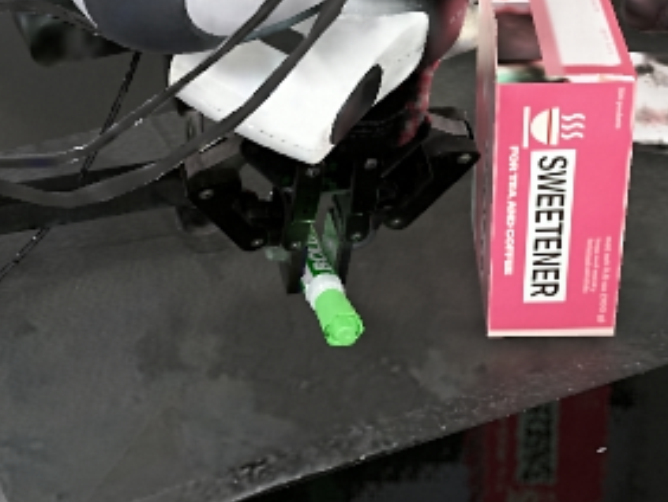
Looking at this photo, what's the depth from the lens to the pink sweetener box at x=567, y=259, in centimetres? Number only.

83.3

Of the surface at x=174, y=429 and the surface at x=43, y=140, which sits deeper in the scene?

surface at x=43, y=140

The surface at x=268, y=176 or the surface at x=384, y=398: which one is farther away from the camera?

surface at x=384, y=398

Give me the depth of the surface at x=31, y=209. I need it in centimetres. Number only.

85.8

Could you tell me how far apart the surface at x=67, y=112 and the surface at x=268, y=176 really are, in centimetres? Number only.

42.0

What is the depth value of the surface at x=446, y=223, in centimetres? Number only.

95.8

